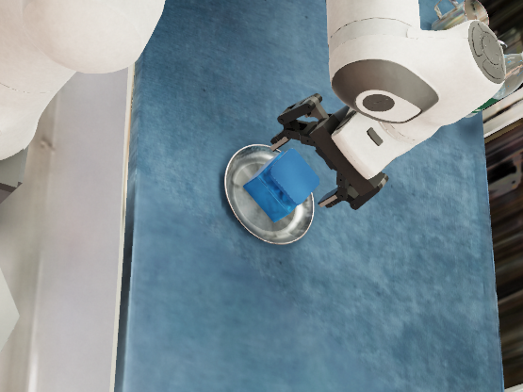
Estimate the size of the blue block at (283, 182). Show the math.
True size ≈ 8.2 cm
Edge pixels: (258, 204), (307, 163)
Size in the image = √((307 - 258)² + (204 - 163)²) = 64 px
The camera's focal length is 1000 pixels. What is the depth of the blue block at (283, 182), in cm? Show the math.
Depth = focal length · true size / size in the image = 1000 · 8.2 / 64 = 128.1 cm
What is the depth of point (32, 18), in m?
0.760
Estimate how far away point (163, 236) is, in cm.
117.6
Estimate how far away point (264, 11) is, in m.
1.407
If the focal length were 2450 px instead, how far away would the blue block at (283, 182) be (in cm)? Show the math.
Depth = focal length · true size / size in the image = 2450 · 8.2 / 64 = 313.9 cm
